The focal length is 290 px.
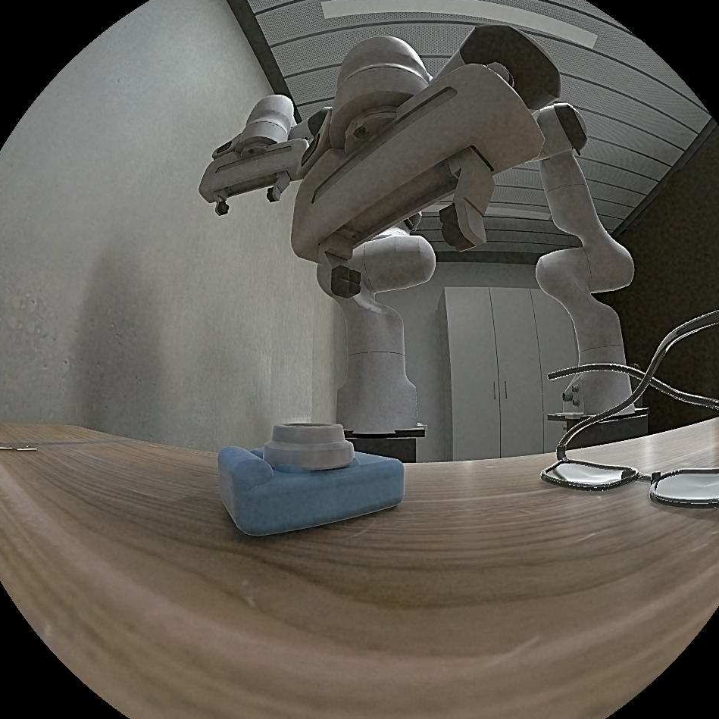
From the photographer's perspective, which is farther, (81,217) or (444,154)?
(81,217)

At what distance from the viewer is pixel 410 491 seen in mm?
154

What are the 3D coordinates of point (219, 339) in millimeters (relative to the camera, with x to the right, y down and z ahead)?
(-430, -62, 830)

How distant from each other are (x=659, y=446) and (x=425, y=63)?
161.5cm

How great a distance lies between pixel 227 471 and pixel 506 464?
19.6 cm

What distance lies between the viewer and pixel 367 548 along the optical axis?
85mm

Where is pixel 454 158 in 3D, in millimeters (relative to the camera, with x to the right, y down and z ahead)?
(46, -100, 116)

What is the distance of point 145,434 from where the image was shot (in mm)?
518

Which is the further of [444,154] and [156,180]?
[156,180]

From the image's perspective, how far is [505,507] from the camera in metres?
0.111

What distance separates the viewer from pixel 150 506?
101 millimetres

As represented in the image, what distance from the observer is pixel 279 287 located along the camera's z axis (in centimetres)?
127.3

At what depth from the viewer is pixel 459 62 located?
0.492 ft

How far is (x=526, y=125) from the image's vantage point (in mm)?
88

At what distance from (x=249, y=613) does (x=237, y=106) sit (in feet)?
4.372

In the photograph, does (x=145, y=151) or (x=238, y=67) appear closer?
(x=145, y=151)

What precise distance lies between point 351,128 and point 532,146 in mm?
122
